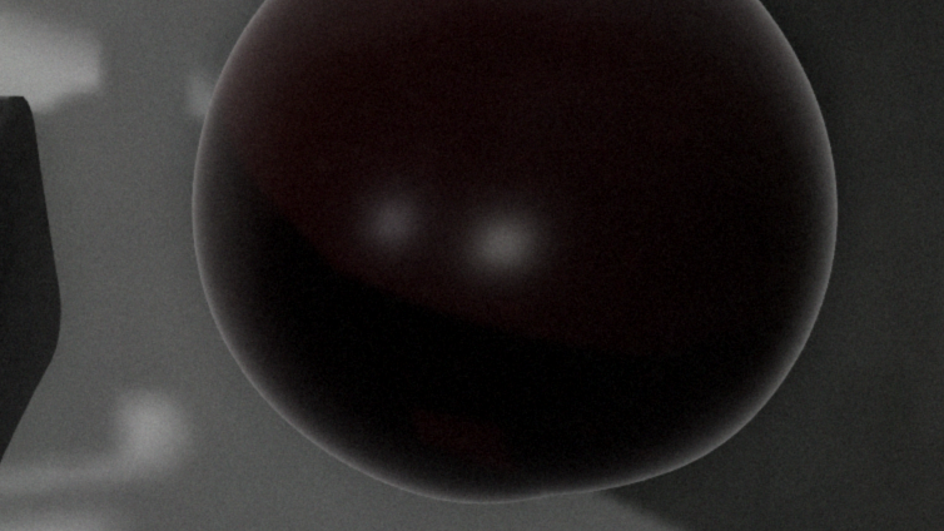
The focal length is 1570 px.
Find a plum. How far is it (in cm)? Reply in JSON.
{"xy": [412, 281], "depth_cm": 11.3}
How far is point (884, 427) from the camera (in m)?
0.177
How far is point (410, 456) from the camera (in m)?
0.121
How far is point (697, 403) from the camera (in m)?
0.121
